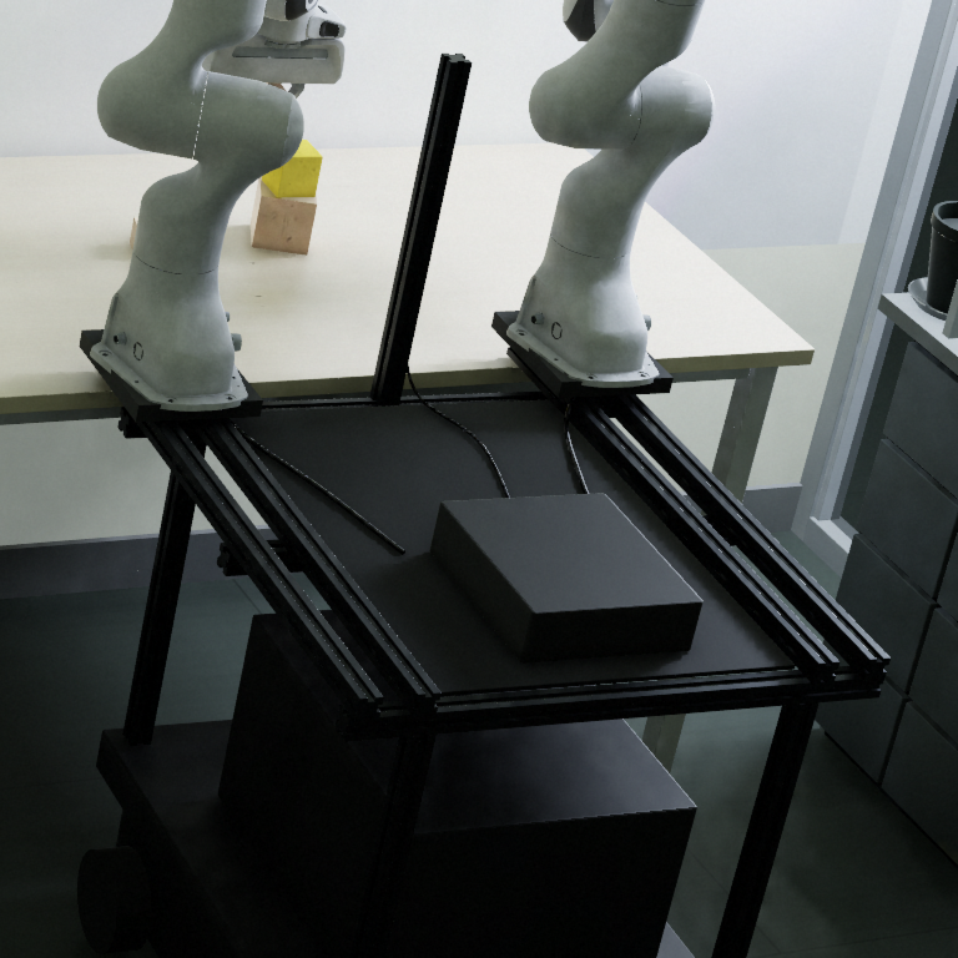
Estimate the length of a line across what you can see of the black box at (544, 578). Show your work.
Physical span ≈ 26.4 cm
Opposite edges: (455, 583), (677, 572)
Apparent span = √((677 - 455)² + (583 - 572)²) = 222 px
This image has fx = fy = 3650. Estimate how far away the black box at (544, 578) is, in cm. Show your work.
Distance = focal length × physical span / apparent span = 3650 × 26.4 / 222 = 434.1 cm
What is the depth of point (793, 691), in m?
4.329
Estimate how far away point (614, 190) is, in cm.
478.1
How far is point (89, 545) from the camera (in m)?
5.674
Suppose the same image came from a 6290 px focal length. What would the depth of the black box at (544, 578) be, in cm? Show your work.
Distance = focal length × physical span / apparent span = 6290 × 26.4 / 222 = 748.0 cm
